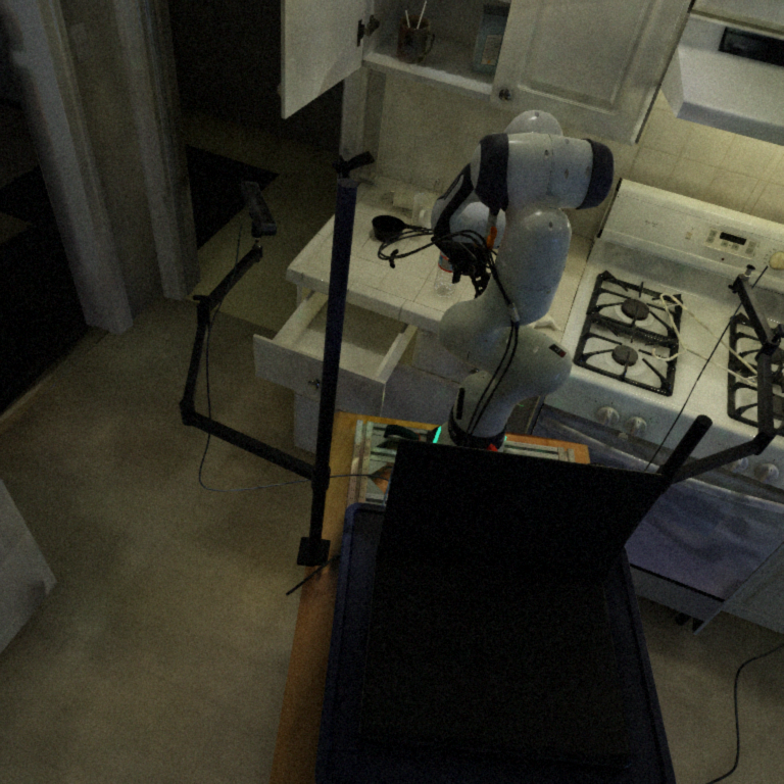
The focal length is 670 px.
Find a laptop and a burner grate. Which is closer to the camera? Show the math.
Laptop: at (476, 570), depth ~ 108.3 cm
Burner grate: at (667, 390), depth ~ 170.7 cm
Depths: 108.3 < 170.7
Closer to the camera: laptop
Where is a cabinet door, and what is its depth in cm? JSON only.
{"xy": [310, 27], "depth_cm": 146.0}
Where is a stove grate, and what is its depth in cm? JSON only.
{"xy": [595, 307], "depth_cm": 189.9}
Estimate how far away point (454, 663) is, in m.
0.973
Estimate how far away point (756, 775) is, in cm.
197.6
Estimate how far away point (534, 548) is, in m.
1.054
